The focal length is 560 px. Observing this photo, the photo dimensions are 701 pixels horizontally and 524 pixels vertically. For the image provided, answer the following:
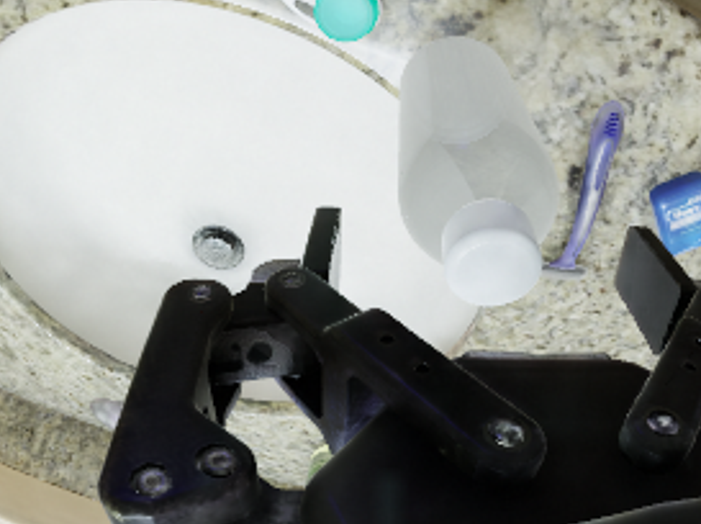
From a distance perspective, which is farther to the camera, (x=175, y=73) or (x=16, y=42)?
(x=175, y=73)

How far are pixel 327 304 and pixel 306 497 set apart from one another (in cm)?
4.1

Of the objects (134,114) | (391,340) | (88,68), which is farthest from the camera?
(134,114)

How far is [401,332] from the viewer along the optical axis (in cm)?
9.5

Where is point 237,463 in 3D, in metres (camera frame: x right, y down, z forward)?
(-0.016, 0.028, 0.075)

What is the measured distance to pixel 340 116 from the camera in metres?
0.436

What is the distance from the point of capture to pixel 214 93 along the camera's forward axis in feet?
1.464

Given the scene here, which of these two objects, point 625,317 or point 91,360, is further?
point 91,360

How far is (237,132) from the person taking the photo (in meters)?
0.479

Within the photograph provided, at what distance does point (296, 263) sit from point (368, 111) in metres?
0.306

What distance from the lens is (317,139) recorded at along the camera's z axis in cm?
46.7

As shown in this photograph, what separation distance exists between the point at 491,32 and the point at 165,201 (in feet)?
1.260

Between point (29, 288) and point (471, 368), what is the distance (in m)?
0.500

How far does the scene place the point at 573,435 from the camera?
0.267ft

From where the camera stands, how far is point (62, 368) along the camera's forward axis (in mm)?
486

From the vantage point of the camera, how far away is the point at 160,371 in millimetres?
91

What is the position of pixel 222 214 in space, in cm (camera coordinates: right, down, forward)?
(-12.9, -4.7, 55.1)
